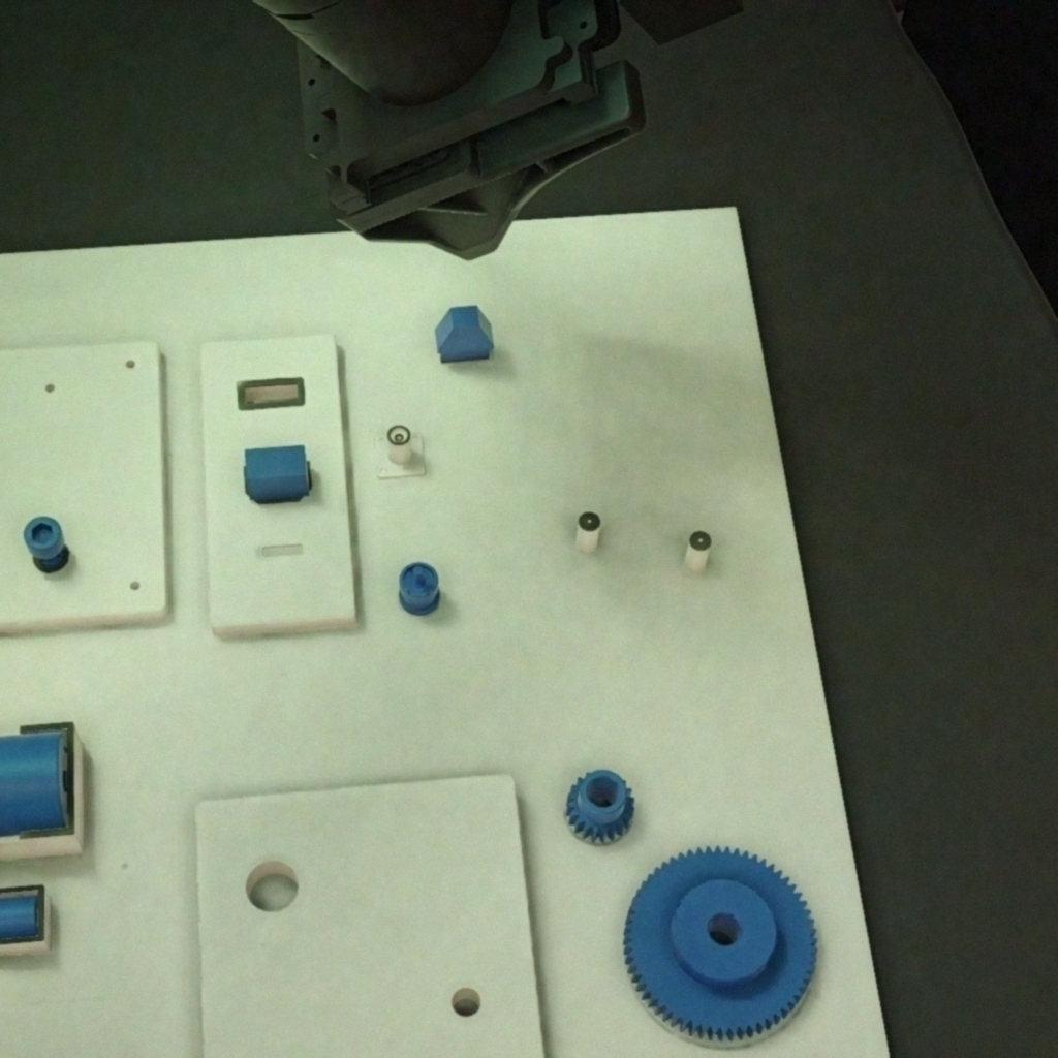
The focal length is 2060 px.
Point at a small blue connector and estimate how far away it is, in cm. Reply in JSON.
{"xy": [457, 337], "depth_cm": 75.6}
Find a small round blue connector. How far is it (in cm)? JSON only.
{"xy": [423, 584], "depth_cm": 71.7}
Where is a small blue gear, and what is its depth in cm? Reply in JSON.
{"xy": [579, 807], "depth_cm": 68.5}
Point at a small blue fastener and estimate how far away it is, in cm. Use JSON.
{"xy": [44, 531], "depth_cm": 71.1}
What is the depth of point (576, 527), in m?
0.744
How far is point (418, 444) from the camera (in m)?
0.755
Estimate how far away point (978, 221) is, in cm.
81.7
